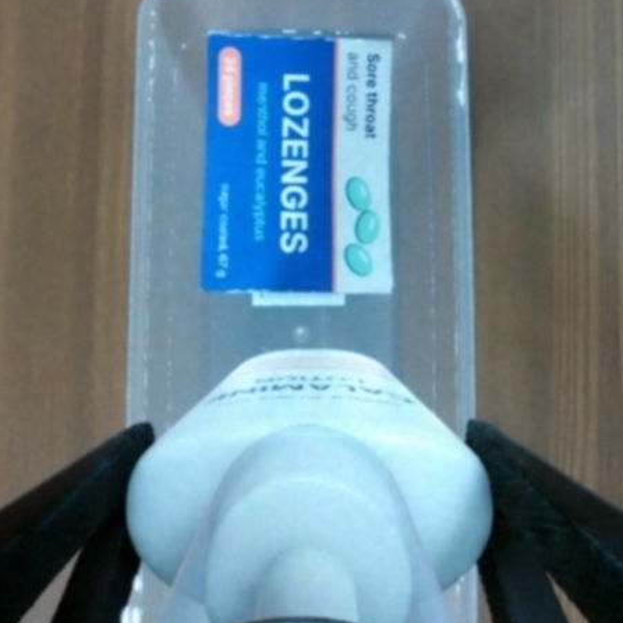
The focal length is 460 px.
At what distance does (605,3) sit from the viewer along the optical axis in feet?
0.898

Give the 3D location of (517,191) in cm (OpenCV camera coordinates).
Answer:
(12.7, -7.5, 28.0)

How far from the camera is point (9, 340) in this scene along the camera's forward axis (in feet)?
0.913

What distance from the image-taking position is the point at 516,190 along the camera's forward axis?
0.917ft

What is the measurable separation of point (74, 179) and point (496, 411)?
0.953 feet

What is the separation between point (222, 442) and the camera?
0.248ft

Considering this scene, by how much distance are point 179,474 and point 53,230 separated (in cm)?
25.1

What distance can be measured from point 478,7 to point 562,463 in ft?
0.932

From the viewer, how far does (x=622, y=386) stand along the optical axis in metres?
0.288

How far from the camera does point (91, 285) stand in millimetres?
277

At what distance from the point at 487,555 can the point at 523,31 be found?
306mm

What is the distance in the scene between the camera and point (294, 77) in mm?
188

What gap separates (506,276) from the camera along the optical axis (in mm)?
282

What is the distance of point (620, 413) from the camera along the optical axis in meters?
0.289

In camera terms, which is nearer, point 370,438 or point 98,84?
point 370,438

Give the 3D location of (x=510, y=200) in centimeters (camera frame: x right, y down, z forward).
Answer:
(12.3, -6.9, 28.0)

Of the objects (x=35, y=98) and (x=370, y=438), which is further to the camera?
(x=35, y=98)

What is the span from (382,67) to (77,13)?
20.8cm

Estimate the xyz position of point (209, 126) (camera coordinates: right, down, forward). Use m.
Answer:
(-0.043, -0.078, 0.187)

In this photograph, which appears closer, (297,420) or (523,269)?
(297,420)

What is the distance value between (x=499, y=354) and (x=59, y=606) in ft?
0.847
